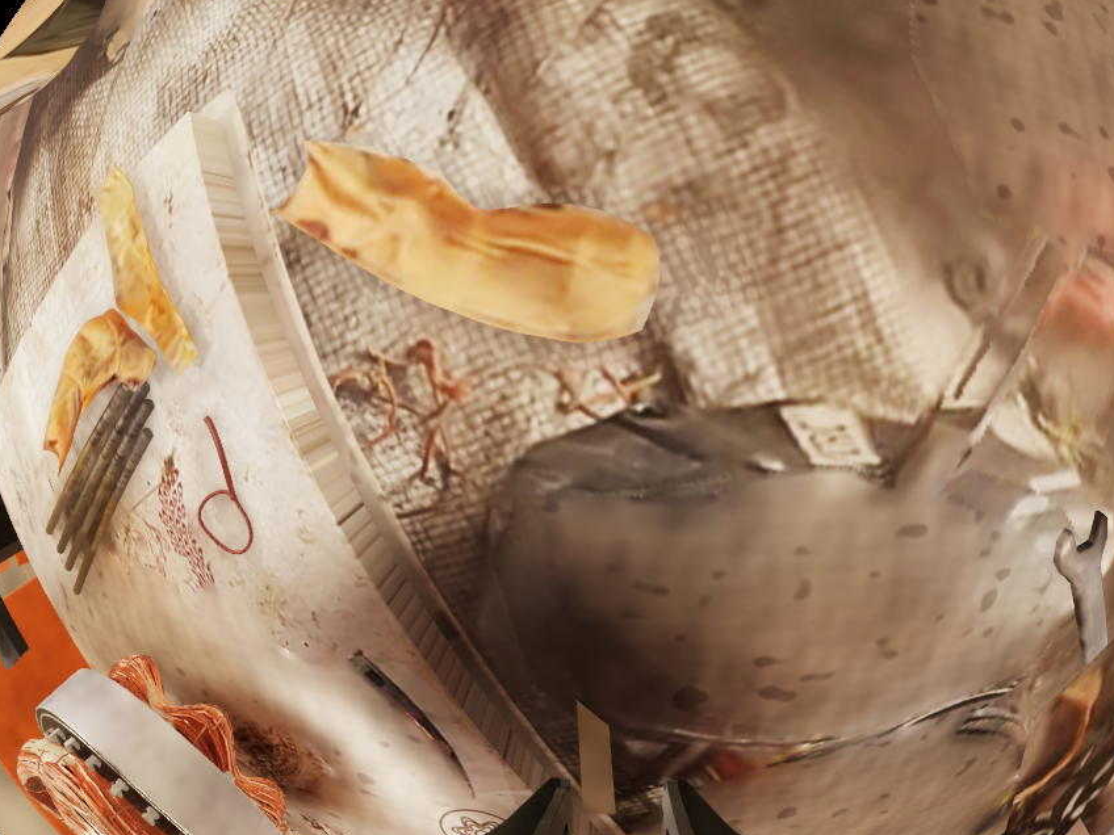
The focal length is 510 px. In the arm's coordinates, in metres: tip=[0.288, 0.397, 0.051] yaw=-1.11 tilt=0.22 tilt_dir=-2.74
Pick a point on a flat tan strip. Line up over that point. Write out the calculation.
Flat tan strip: pixel (597, 746)
Spot straight below the gripper: (620, 693)
Error right in the picture ≈ -0.007 m
Error up in the picture ≈ -0.023 m
Picture right, in the arm's axes = (cos(yaw), sin(yaw)) = (cos(-1.11), sin(-1.11)) = (0.445, -0.896)
Picture up, in the arm's axes = (-sin(yaw), cos(yaw)) = (0.896, 0.445)
Move = error right × picture right + error up × picture up = -0.007 × (0.445, -0.896) + (-0.023) × (0.896, 0.445) = (-0.024, -0.004) m
Target = tip + move = (0.288, 0.397) + (-0.024, -0.004) = (0.264, 0.393) m
Length of the move = √((-0.024)² + (-0.004)²) = 0.024 m
Already lined up (within 0.02 m)? 0.024 ≥ 0.02, so no
